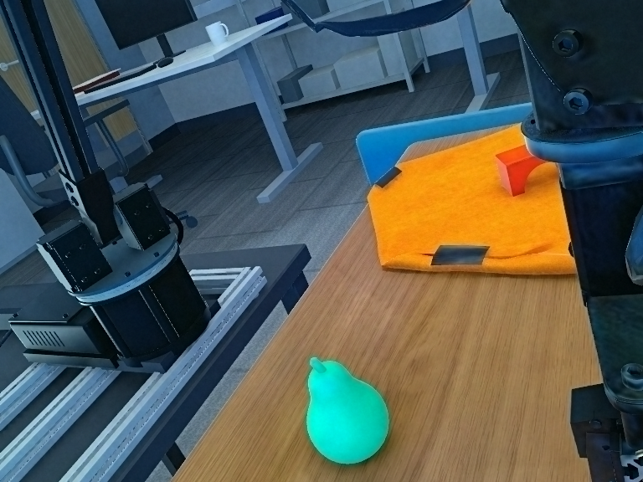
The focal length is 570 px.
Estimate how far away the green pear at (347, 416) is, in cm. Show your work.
Physical span: about 4.4 cm
Opposite edges: (346, 463), (349, 372)
Span in pixels = sqrt((349 - 346)^2 + (463 - 372)^2) = 91 px
Distance = focal length * physical span / span in pixels = 570 * 4.4 / 91 = 27.6 cm
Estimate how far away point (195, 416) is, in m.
1.510
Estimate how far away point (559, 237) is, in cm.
39.4
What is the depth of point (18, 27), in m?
0.326
